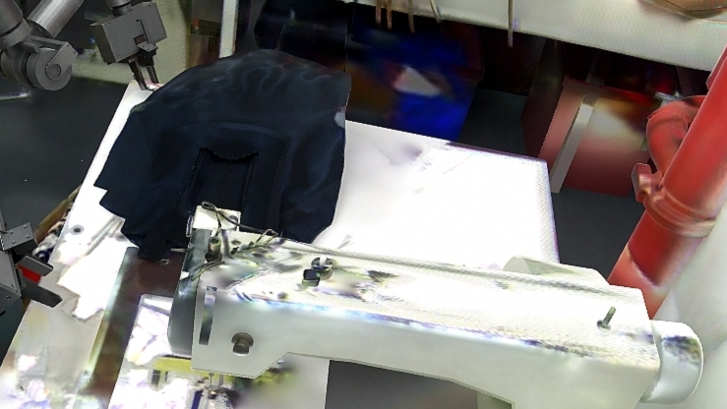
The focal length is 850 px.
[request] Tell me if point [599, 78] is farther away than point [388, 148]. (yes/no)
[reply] yes
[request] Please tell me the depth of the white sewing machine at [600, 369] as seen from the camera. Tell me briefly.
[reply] The estimated depth of the white sewing machine at [600, 369] from the camera is 118 cm.
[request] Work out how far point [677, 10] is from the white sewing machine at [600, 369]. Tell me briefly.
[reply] distance from point [677, 10] to the white sewing machine at [600, 369] is roughly 219 cm
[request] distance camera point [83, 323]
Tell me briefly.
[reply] From the viewpoint of this photo, point [83, 323] is 143 cm away.
